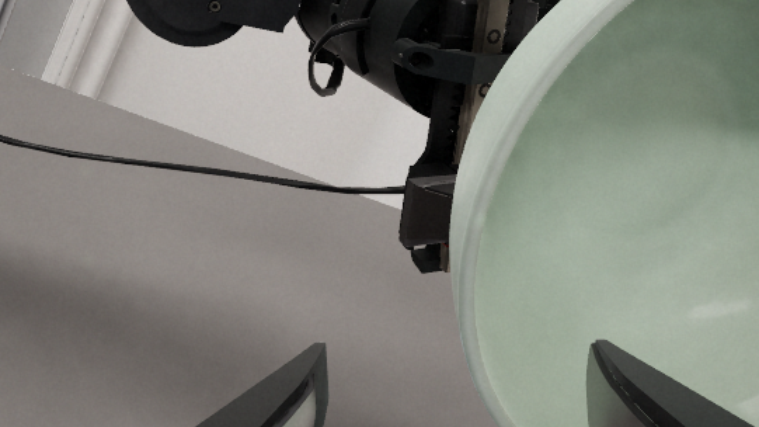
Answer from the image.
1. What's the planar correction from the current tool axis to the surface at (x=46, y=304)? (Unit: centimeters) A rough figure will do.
22 centimeters left, 17 centimeters down.
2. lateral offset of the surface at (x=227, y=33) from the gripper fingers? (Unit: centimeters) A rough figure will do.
9 centimeters left.
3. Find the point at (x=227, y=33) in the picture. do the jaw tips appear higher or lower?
Lower.
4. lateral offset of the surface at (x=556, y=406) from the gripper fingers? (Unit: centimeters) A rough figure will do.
3 centimeters right.
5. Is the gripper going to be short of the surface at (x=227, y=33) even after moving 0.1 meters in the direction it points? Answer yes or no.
Yes.
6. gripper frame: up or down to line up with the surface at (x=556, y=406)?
Down.
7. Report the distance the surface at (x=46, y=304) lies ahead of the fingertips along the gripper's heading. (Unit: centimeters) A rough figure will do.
27 centimeters.
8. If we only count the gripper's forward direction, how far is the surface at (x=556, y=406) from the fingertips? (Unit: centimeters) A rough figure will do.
5 centimeters.
